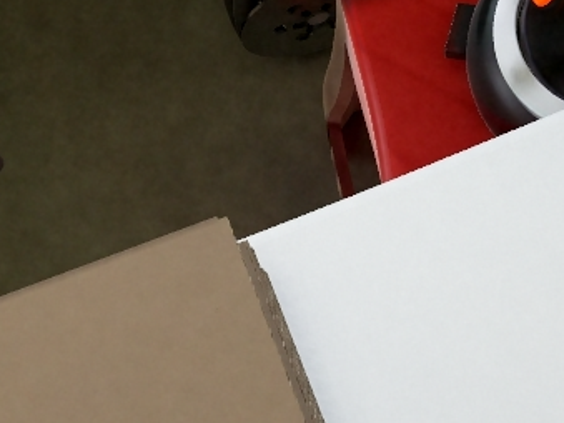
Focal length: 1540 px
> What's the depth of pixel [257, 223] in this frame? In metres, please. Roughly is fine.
around 1.5m
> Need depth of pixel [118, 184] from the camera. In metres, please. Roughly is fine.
around 1.5m
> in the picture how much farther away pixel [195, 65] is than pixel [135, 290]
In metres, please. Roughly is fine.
around 1.0m
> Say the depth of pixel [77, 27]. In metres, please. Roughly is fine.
around 1.6m
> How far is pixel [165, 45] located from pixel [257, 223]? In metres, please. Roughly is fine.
around 0.2m
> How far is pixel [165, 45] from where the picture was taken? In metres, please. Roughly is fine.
around 1.6m
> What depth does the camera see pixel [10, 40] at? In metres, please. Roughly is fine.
around 1.6m
